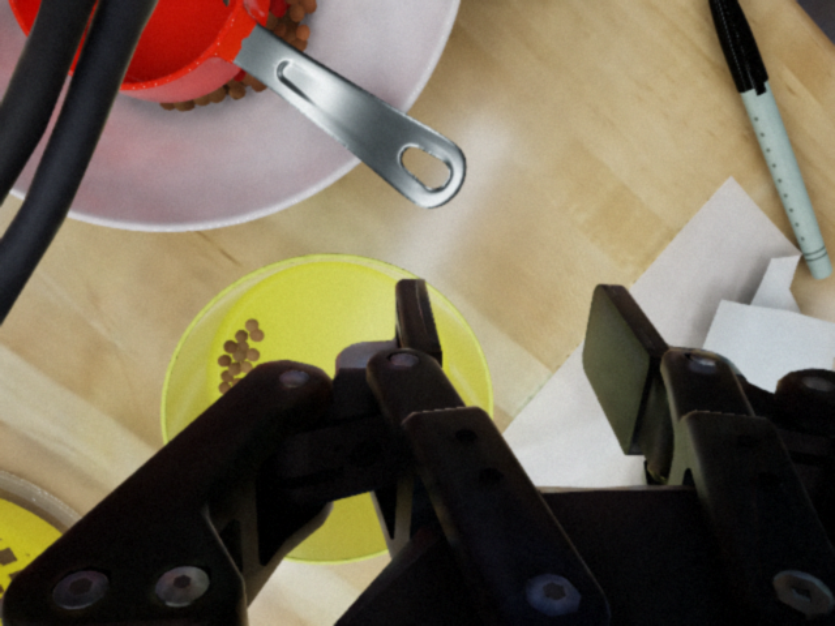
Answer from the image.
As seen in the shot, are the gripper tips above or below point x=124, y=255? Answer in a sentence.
The gripper tips appear below point x=124, y=255 in the shot.
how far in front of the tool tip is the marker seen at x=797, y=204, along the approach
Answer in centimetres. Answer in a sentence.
The fingertips would draw level with the marker seen at x=797, y=204 after a forward move of 14.1 centimetres.
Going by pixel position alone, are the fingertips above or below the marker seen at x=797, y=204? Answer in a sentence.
The fingertips appear below the marker seen at x=797, y=204 in the shot.
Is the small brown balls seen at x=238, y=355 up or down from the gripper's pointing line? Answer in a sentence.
To aim directly at the small brown balls seen at x=238, y=355, the end effector must shift, in its own frame, down.
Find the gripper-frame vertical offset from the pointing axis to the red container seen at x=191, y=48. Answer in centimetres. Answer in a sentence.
The up/down move of the end effector in its own frame that lines it up with the red container seen at x=191, y=48 is 5.0 centimetres up.
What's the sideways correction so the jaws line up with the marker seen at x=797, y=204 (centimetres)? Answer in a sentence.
Compared with the fingertips, the marker seen at x=797, y=204 sits off to the side by 14.4 centimetres right.
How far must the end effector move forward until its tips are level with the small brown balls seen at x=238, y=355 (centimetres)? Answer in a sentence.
Along the gripper's pointing direction, the small brown balls seen at x=238, y=355 lies ahead of the fingertips by 11.4 centimetres.
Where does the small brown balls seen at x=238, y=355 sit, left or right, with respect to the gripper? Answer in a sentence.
To grasp the small brown balls seen at x=238, y=355, the jaws have to slide left.
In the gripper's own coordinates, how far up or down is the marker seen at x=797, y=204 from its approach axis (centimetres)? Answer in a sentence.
The up/down offset of the marker seen at x=797, y=204 from the tool axis, in the tool frame, is 1.5 centimetres down.
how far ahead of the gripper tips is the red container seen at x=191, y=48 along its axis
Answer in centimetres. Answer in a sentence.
The red container seen at x=191, y=48 lies ahead of the gripper tips, along the gripper axis, by 10.8 centimetres.
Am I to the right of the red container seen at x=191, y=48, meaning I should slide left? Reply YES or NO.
YES
